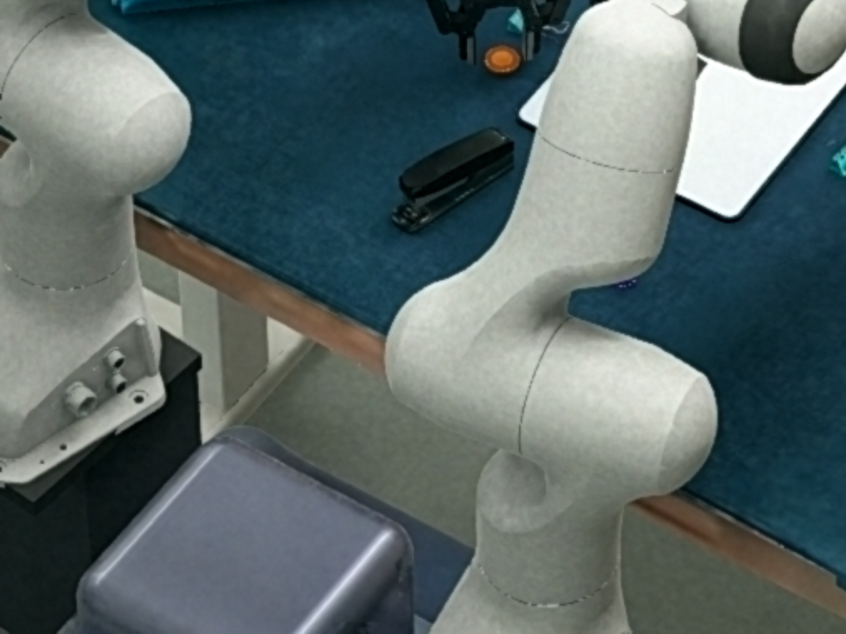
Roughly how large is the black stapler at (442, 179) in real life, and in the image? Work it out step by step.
Actual span ≈ 12.0 cm
Edges: (392, 213), (508, 136)
Span in the image = sqrt((508 - 392)^2 + (213 - 136)^2) = 139 px
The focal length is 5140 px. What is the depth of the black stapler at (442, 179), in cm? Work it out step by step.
Depth = focal length * actual span / span in the image = 5140 * 12.0 / 139 = 443.7 cm
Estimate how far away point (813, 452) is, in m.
4.215
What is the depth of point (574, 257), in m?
3.726
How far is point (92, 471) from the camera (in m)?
4.228
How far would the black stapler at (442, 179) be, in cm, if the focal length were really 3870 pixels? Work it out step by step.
Depth = focal length * actual span / span in the image = 3870 * 12.0 / 139 = 334.1 cm
